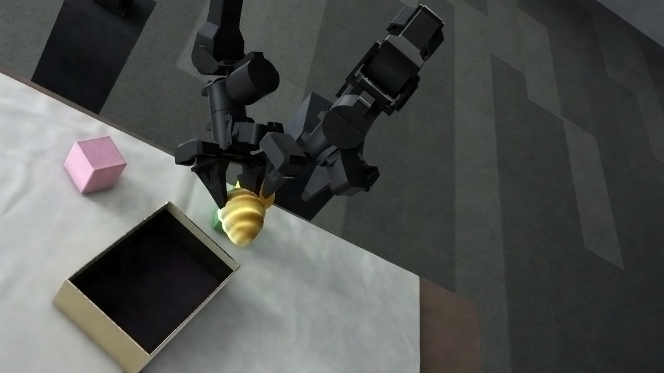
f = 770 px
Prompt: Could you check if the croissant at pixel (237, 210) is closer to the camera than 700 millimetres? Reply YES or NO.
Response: NO

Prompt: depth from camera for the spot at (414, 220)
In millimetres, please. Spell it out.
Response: two thousand nine hundred fifty-one millimetres

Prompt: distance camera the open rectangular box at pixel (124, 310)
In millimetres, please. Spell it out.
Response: one thousand one hundred forty-two millimetres

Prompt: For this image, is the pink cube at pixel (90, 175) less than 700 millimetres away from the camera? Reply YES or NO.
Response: NO

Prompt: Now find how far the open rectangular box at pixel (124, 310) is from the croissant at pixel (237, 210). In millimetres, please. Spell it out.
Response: two hundred twenty-five millimetres

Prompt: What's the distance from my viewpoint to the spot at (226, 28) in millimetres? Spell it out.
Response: one thousand one hundred eighty-seven millimetres

